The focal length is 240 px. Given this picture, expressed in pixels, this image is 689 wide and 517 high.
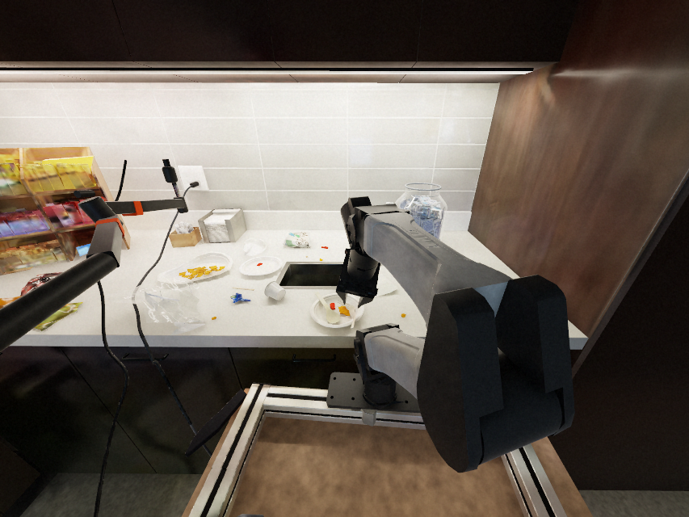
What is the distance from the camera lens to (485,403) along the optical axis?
14.7 centimetres

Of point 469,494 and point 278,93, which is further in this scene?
point 278,93

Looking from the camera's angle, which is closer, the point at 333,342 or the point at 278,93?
the point at 333,342

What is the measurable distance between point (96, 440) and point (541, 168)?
5.844ft

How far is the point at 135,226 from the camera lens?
131.3cm

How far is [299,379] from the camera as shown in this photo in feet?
2.364

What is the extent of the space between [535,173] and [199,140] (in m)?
1.339

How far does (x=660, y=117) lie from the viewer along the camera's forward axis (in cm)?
43.5

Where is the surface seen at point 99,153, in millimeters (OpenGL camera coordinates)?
(-1118, 483, -1174)

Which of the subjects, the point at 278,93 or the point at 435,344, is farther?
the point at 278,93

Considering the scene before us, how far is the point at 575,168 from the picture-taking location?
2.012ft

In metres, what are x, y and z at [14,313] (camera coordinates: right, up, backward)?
(-0.250, -0.041, -0.198)

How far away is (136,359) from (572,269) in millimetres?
1187

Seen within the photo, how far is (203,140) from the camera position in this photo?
44.15 inches

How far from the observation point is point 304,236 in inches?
42.73

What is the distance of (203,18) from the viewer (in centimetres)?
66.9

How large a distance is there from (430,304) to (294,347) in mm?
551
